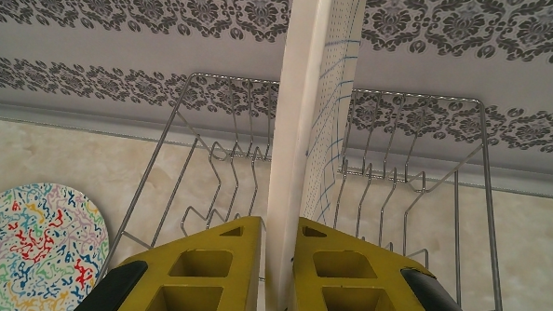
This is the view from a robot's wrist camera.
Query: Quick one: depth of the white plate at pixel (302, 171)?
Result: about 5.4cm
Query: The metal wire dish rack at pixel (493, 257) — depth?
Result: about 27.6cm
Query: Can you measure the spot at pixel (419, 80) to the white plate at pixel (302, 171)?
Result: about 34.8cm
Query: What's the distance from my viewpoint to the spot at pixel (71, 101)?
Result: about 53.8cm
Query: is the spot at pixel (155, 267) closer than 4cm to the camera
(Y/N)
Result: N
Query: The spot at pixel (125, 121) and the spot at pixel (43, 242): which is further from the camera?
Result: the spot at pixel (125, 121)
Query: How distant is the spot at pixel (516, 167) from the metal wire dish rack at pixel (493, 257)?
Result: about 23.0cm
